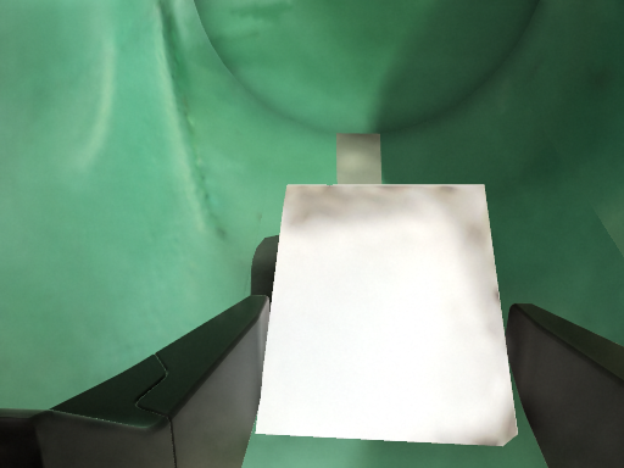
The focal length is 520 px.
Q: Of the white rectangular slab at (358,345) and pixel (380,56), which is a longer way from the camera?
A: pixel (380,56)
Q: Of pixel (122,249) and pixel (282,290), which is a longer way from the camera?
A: pixel (122,249)
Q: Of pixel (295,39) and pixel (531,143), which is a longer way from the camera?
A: pixel (295,39)
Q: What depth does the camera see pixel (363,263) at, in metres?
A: 0.108 meters
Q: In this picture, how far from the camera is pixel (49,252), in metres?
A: 0.127 meters
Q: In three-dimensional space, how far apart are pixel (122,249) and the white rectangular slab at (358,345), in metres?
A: 0.083 meters
